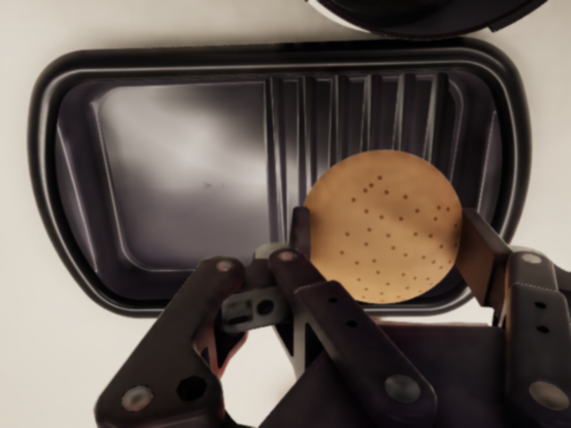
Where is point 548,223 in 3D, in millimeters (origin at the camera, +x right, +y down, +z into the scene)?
(159, 6, 245)

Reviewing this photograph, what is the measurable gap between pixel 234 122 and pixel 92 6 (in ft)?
0.296

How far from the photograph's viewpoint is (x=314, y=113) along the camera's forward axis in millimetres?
220

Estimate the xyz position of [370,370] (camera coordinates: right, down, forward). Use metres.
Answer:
(0.016, 0.029, 0.076)

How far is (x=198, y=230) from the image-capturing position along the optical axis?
0.251 metres

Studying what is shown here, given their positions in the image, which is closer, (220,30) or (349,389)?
(349,389)

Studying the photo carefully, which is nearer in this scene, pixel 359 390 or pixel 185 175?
pixel 359 390

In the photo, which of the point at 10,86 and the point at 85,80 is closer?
the point at 85,80

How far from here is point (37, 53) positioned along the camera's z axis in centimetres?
21.4

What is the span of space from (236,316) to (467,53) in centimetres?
15.1

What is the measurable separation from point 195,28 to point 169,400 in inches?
7.34

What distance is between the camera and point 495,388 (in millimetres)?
80

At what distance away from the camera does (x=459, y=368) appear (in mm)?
85

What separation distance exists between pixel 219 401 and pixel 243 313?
4.3cm

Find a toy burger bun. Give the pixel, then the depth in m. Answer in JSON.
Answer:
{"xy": [373, 216], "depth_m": 0.147}

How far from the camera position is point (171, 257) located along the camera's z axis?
259 mm

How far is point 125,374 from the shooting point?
8.1 cm

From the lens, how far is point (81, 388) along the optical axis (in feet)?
1.021
